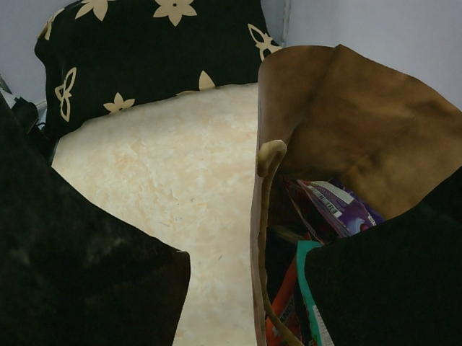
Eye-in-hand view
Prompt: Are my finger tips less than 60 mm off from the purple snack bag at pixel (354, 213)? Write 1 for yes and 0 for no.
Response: 0

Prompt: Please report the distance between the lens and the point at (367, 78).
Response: 127 mm

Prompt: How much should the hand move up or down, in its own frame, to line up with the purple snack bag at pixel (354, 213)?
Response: 31 mm down

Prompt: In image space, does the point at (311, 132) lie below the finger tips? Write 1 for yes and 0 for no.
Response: 0

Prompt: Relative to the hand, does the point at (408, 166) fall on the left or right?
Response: right

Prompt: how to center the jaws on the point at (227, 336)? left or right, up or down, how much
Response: 11 mm left and 226 mm down

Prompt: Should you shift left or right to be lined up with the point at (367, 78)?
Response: right

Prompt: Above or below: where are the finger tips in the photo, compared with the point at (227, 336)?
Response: above

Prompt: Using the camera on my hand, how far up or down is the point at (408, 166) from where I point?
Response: 5 mm up

